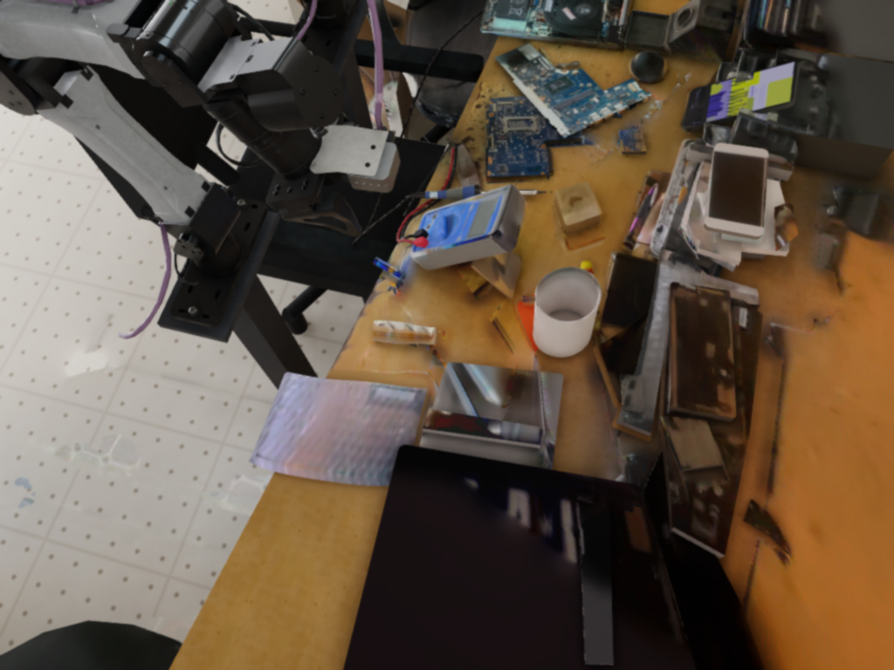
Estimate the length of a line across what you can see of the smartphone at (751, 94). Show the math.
Real span ≈ 16.0 cm
Endpoints: (686, 113), (797, 82)
Span in pixels = √((797 - 686)² + (113 - 82)²) = 115 px
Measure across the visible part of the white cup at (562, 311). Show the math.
Real span ≈ 7.6 cm
Endpoints: (534, 310), (596, 313)
Span in pixels = √((596 - 534)² + (313 - 310)²) = 62 px
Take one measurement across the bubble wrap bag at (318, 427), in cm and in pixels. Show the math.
Real span ≈ 19.8 cm
Endpoints: (265, 421), (415, 439)
Span in pixels = √((415 - 265)² + (439 - 421)²) = 151 px
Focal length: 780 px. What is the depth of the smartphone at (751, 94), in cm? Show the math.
Distance = focal length · real span / span in pixels = 780 · 16.0 / 115 = 108.5 cm
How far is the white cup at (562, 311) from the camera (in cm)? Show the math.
Distance = focal length · real span / span in pixels = 780 · 7.6 / 62 = 95.6 cm
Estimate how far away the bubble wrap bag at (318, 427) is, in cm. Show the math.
Distance = focal length · real span / span in pixels = 780 · 19.8 / 151 = 102.3 cm
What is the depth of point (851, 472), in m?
0.952
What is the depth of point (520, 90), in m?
1.230
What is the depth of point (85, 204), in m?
2.140
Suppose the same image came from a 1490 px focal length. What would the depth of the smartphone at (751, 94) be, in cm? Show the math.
Distance = focal length · real span / span in pixels = 1490 · 16.0 / 115 = 207.3 cm
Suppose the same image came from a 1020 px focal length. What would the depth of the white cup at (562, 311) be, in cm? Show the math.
Distance = focal length · real span / span in pixels = 1020 · 7.6 / 62 = 125.0 cm
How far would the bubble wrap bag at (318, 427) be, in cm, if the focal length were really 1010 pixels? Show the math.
Distance = focal length · real span / span in pixels = 1010 · 19.8 / 151 = 132.4 cm
